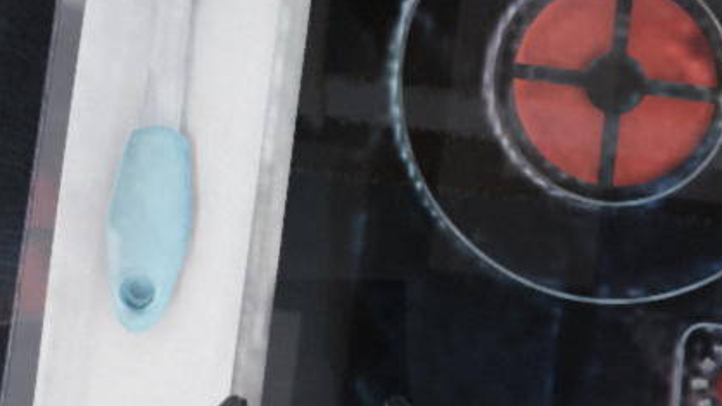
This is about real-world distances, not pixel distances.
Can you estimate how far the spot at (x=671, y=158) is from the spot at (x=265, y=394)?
~0.115 m.
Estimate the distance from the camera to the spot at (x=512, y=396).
~0.173 m.
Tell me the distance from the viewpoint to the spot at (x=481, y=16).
~0.180 m.
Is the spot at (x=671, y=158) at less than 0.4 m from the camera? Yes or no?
Yes.
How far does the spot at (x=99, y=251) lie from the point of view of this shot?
~0.176 m.
